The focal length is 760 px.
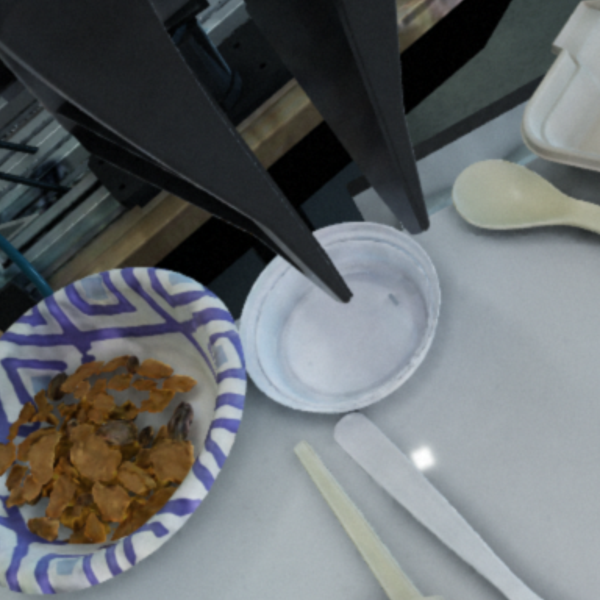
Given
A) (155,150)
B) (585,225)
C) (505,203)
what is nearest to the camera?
(155,150)

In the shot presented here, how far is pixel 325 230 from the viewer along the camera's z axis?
14.07 inches

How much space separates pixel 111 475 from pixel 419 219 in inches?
8.08

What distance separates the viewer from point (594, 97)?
35.1 cm

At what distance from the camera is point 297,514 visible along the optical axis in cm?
30.8

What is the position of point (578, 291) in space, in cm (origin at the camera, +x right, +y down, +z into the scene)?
(11.7, -0.4, 31.0)

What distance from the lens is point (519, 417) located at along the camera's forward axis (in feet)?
0.953

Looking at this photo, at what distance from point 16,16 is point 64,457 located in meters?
0.292

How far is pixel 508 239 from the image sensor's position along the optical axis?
338 mm

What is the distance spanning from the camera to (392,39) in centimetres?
16.0

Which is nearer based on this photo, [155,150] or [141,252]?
[155,150]

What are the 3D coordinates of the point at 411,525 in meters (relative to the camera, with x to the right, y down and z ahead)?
(0.044, 0.088, 0.285)

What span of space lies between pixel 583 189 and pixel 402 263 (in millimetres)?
87

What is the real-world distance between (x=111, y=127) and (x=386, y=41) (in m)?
0.060

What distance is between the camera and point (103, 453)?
13.54 inches

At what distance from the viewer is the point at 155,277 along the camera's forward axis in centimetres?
35.7
